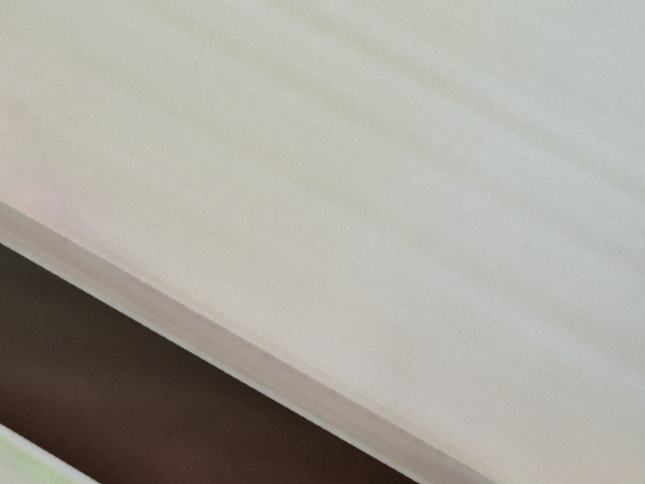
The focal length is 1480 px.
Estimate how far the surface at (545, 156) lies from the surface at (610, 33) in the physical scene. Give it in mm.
Estimated: 10 millimeters.

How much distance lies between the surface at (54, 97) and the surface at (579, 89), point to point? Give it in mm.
About 32 millimeters apart.

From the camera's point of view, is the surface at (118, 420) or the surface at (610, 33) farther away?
The surface at (118, 420) is deeper.

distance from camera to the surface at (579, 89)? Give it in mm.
About 93 millimeters from the camera.

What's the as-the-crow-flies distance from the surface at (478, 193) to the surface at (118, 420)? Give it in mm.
Somewhere around 117 millimeters.

